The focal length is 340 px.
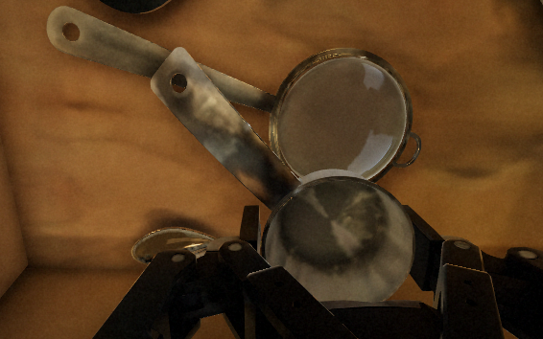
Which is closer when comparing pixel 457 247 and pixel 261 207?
pixel 457 247

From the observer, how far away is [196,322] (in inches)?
4.47

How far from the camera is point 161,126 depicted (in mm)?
170

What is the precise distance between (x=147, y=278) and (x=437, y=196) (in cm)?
16.9

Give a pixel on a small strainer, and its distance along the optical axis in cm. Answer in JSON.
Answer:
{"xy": [362, 136], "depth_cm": 15.5}

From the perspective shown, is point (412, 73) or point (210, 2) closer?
point (210, 2)

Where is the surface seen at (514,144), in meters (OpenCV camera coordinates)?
(0.136, -0.014, 0.194)

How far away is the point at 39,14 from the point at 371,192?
169 mm

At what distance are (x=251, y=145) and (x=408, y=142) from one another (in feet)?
0.325

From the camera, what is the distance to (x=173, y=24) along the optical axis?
0.503ft

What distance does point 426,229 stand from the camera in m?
0.136

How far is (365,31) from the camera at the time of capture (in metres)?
0.163

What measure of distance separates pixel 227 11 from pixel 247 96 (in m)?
0.038

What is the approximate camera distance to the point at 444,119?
0.184 metres

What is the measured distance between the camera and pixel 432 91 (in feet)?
0.582

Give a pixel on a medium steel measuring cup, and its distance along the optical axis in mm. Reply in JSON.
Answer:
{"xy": [376, 244], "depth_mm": 170}

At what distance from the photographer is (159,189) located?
7.18 inches

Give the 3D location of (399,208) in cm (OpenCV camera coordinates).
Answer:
(5.0, 1.5, 13.5)

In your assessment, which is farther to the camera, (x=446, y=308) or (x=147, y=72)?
(x=147, y=72)
